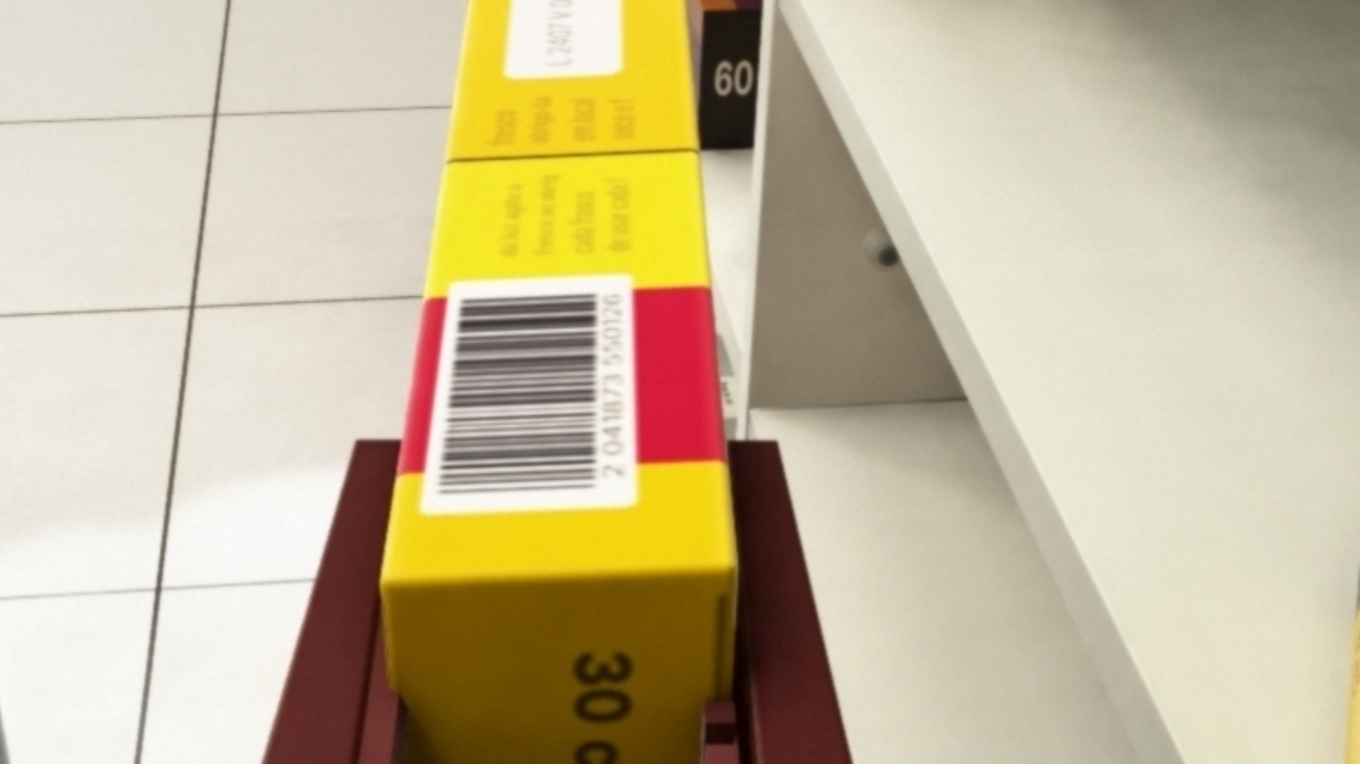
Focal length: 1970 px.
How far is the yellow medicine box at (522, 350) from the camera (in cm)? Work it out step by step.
Actual size ≈ 2.2 cm
Endpoints: (416, 350), (718, 350)
Size in pixels = 718 - 416 = 302 px
Distance = focal length * actual size / size in pixels = 1970 * 2.2 / 302 = 14.4 cm
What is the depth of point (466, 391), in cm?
14.0
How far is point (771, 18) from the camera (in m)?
0.55
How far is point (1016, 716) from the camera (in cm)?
50.1
